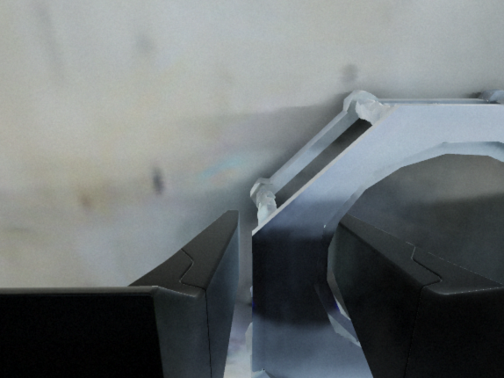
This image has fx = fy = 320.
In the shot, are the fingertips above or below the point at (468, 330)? above
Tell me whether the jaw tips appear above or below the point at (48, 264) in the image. above
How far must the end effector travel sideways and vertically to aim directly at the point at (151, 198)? left 0.048 m; up 0.004 m
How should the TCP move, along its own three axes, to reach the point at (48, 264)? left 0.093 m; down 0.026 m; forward 0.013 m
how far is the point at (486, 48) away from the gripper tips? 0.087 m
